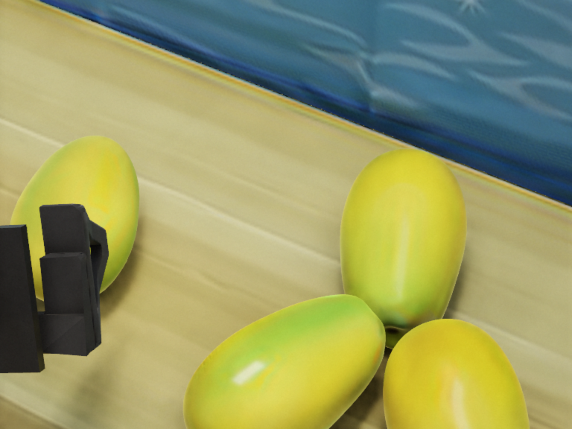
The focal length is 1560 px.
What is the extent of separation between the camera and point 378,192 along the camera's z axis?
825 mm

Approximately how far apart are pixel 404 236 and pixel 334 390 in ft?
0.32

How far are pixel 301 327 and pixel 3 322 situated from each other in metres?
0.15

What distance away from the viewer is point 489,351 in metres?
0.75

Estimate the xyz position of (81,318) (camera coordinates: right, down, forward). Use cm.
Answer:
(-9.0, 4.6, 68.8)

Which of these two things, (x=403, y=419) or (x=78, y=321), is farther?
(x=403, y=419)

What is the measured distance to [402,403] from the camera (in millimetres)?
741

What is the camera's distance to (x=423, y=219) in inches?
32.03

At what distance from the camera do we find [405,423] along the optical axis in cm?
73.7

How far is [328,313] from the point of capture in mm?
772

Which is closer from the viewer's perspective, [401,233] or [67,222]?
[67,222]

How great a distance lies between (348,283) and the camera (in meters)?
0.82

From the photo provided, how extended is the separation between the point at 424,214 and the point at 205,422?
6.52 inches

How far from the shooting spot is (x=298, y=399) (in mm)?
743

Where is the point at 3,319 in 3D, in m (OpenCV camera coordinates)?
(-0.123, 0.046, 0.677)

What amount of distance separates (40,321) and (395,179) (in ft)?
0.73

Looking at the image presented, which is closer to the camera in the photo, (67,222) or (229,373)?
(67,222)
